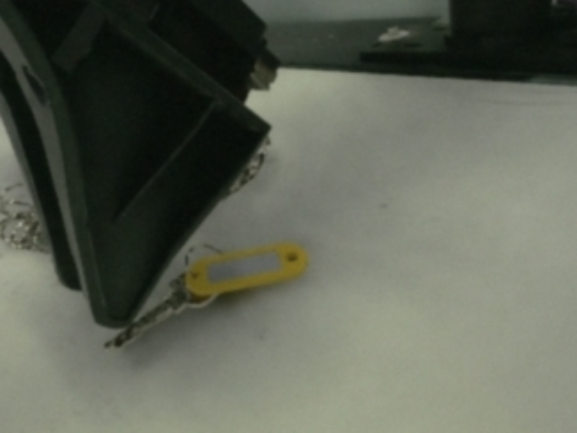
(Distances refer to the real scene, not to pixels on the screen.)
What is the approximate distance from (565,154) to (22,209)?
0.305 meters

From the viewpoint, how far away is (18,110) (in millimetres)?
150

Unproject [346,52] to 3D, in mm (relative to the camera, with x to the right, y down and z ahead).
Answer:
(50, -146, 441)

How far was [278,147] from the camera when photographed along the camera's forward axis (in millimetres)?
305

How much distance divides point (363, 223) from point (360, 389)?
0.085 metres

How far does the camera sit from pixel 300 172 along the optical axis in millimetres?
271

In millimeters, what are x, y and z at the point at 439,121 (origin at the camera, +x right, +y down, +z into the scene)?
(85, -54, 288)

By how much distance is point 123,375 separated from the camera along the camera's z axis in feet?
0.557

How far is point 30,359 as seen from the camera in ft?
0.610

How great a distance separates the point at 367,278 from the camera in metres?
0.187

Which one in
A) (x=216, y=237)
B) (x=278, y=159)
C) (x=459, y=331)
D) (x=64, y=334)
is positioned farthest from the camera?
(x=278, y=159)

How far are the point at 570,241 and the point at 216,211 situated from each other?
153mm

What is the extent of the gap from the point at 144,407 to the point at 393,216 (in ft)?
0.408

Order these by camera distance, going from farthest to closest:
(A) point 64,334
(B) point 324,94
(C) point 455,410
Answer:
(B) point 324,94 > (A) point 64,334 > (C) point 455,410

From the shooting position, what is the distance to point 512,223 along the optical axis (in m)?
0.197

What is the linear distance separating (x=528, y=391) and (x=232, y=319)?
0.312 feet

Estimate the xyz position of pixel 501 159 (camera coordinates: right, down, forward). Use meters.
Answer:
(0.098, -0.026, 0.238)

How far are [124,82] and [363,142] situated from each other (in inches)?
6.86

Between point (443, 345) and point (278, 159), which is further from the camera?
point (278, 159)

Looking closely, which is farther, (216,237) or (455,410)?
(216,237)

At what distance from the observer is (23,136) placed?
15.3cm

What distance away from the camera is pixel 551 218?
195mm
